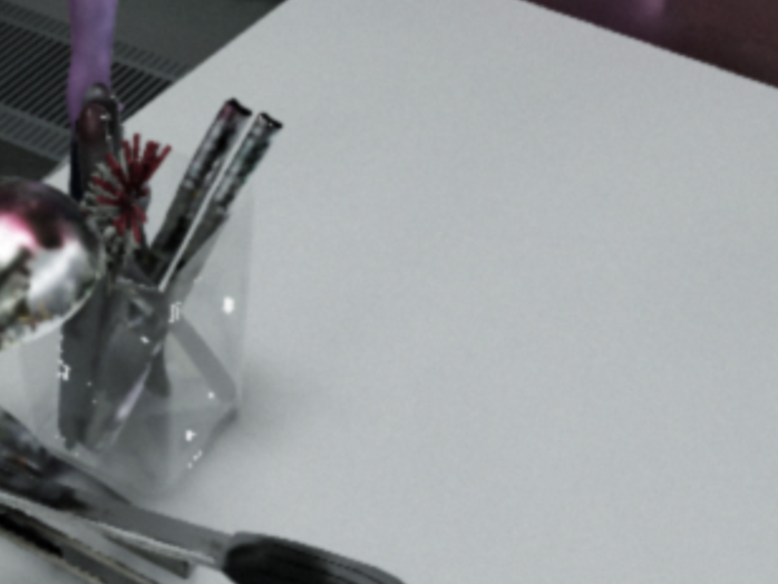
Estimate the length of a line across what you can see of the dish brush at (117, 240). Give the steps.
True size ≈ 7.4 cm
Edges: (112, 294), (129, 140)
Apparent size = √((129 − 112)² + (294 − 140)²) = 155 px
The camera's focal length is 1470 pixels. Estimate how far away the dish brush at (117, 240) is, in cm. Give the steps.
Distance = focal length × true size ÷ apparent size = 1470 × 7.4 ÷ 155 = 70.2 cm
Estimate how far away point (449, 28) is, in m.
1.217
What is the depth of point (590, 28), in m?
1.219
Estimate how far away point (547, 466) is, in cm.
83.7
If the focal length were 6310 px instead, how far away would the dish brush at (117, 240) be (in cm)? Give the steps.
Distance = focal length × true size ÷ apparent size = 6310 × 7.4 ÷ 155 = 301.3 cm
